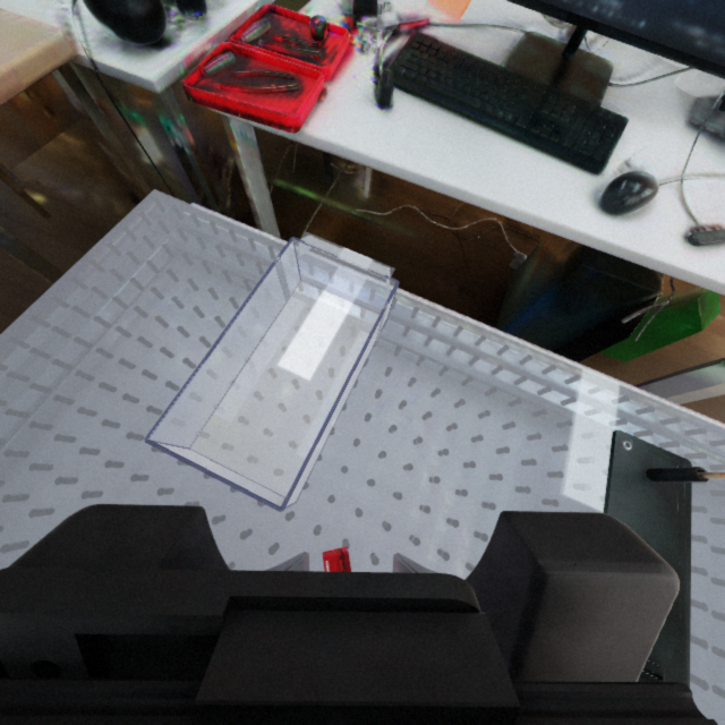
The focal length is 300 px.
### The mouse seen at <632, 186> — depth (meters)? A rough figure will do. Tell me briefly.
0.44 m from the camera.

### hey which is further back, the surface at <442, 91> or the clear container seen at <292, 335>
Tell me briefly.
The surface at <442, 91>, I'd say.

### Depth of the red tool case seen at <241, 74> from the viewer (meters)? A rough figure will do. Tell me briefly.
About 0.51 m from the camera.

